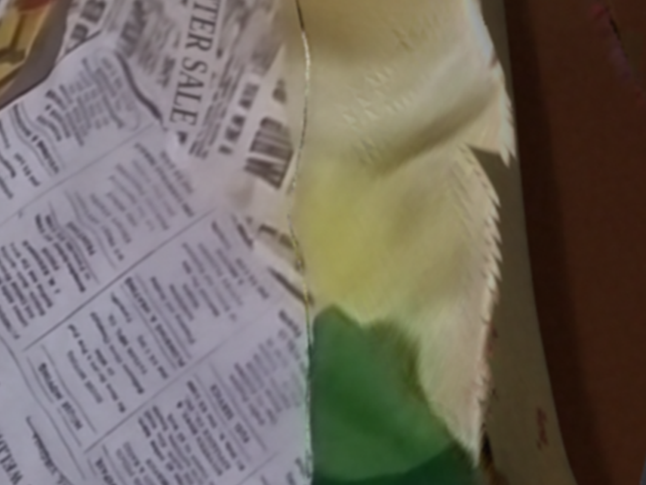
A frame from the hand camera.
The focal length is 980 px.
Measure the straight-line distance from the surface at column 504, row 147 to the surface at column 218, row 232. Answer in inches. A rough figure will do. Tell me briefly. roughly 8 inches
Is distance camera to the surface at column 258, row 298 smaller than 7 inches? nope
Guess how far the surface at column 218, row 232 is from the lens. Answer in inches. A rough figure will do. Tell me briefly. Somewhere near 16 inches.
